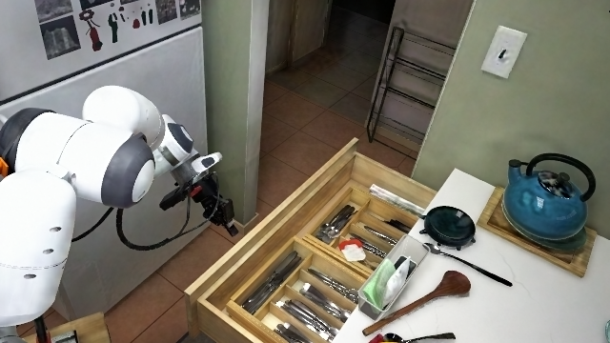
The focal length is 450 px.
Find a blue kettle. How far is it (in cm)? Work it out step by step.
Position in the image: (573, 211)
Opposite edges: (542, 238), (555, 153)
Apparent size = sqrt((555 - 542)**2 + (238 - 153)**2) = 86 px
Real size ~ 21.7 cm
Depth = focal length * real size / apparent size = 450 * 21.7 / 86 = 113.5 cm
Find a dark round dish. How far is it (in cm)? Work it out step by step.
Position in the image: (458, 230)
Opposite edges: (424, 228), (475, 228)
Apparent size = 475 - 424 = 51 px
Real size ~ 13.2 cm
Depth = focal length * real size / apparent size = 450 * 13.2 / 51 = 116.5 cm
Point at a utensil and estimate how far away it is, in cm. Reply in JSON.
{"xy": [433, 247], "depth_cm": 114.6}
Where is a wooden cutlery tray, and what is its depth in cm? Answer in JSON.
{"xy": [267, 318], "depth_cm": 116.4}
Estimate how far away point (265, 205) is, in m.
2.47
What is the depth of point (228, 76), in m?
1.80
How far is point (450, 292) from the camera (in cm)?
103.9
